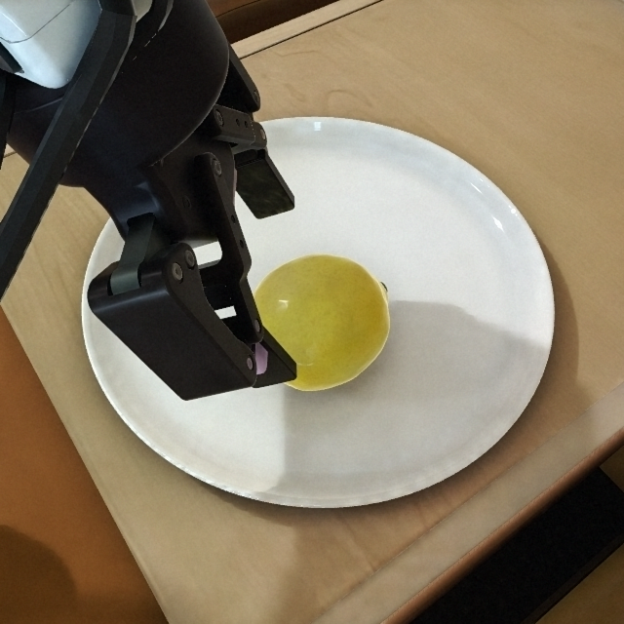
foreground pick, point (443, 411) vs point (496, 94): Point (443, 411)
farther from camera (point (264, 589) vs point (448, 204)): Point (448, 204)
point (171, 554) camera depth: 12 in
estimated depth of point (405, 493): 12 in
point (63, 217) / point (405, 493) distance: 11 in
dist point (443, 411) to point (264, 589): 5 in
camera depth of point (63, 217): 16 in
